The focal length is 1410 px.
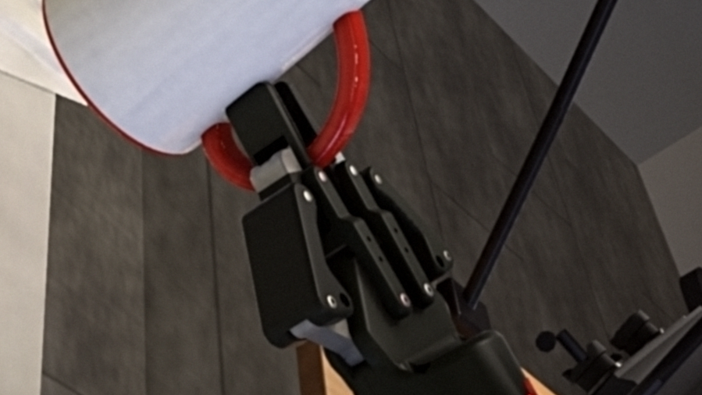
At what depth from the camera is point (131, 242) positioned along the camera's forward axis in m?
2.49

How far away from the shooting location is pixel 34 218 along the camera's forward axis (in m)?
0.66

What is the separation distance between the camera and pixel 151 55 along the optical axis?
21.09 inches

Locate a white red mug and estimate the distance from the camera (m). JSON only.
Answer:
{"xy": [197, 16], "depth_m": 0.527}

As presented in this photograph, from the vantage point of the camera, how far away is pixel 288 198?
20.56 inches

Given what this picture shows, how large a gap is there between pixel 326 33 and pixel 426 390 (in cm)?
14.4

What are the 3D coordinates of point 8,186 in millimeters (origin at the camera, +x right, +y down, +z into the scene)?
(-161, -5, 656)

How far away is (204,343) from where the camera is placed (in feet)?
8.23

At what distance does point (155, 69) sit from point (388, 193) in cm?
11.5

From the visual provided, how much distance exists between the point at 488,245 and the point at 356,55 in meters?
0.73

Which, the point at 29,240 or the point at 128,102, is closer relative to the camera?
the point at 128,102

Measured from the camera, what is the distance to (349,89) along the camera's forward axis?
1.787ft

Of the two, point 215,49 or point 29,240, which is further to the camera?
point 29,240

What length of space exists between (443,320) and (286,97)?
0.11 metres

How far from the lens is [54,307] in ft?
7.22

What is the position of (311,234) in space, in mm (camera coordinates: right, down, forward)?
(-15, 14, 516)

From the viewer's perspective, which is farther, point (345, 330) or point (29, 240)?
point (29, 240)

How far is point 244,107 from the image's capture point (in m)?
0.56
